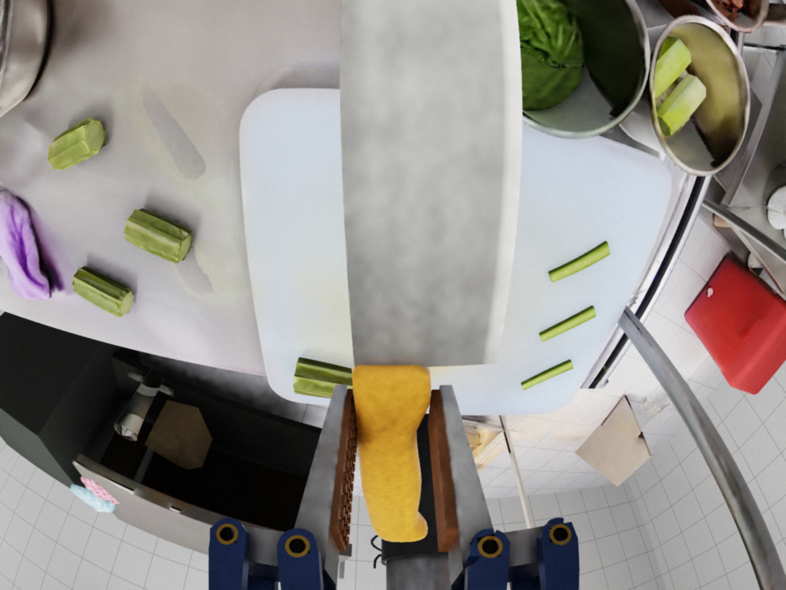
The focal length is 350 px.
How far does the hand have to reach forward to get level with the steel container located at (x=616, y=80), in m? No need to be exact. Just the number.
0.14
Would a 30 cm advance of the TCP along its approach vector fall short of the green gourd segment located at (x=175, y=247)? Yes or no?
no
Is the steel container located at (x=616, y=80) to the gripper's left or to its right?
right
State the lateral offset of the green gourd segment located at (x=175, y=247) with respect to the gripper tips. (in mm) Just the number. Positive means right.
-206
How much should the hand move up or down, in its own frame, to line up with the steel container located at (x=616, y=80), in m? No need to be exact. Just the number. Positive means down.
-0.14
